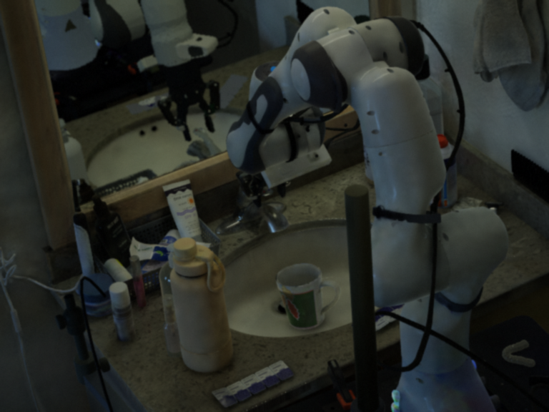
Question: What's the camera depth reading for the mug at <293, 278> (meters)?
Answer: 3.04

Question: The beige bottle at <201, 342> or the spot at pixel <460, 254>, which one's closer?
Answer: spot at pixel <460, 254>

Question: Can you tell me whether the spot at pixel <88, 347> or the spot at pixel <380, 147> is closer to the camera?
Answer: spot at pixel <380, 147>

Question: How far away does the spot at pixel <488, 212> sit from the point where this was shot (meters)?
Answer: 2.33

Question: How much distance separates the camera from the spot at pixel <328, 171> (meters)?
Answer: 3.21

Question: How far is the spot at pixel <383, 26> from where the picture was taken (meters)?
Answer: 2.33

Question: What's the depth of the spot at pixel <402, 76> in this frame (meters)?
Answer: 2.24

